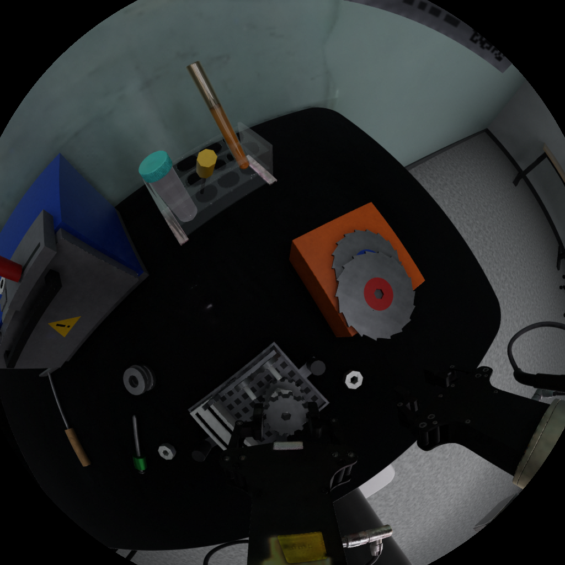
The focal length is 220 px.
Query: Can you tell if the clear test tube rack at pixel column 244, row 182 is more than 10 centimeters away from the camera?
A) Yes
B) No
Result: A
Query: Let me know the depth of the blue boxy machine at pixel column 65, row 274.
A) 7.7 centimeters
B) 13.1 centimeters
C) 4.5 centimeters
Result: B
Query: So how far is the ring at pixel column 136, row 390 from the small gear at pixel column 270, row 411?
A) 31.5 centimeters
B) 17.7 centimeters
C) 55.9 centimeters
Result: B
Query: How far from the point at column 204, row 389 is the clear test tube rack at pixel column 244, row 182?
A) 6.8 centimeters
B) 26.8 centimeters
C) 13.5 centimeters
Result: B
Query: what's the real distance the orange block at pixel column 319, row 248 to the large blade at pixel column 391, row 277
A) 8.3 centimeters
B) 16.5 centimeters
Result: A
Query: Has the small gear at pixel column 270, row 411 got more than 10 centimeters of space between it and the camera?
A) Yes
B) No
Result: A
